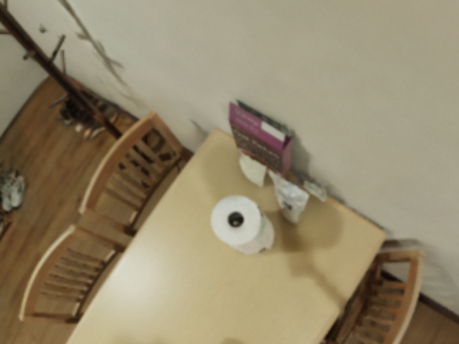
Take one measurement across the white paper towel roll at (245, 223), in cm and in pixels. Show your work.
Physical span ≈ 12.3 cm
Opposite edges: (226, 244), (260, 209)
Span in pixels = √((260 − 226)² + (244 − 209)²) = 49 px
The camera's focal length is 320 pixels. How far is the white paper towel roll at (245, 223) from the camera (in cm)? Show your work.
Depth = focal length × physical span ÷ span in pixels = 320 × 12.3 ÷ 49 = 80.3 cm
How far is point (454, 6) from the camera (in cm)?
28.9
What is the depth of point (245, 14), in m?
0.535
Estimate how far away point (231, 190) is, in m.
1.143
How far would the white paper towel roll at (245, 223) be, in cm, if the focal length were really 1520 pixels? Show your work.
Depth = focal length × physical span ÷ span in pixels = 1520 × 12.3 ÷ 49 = 381.6 cm
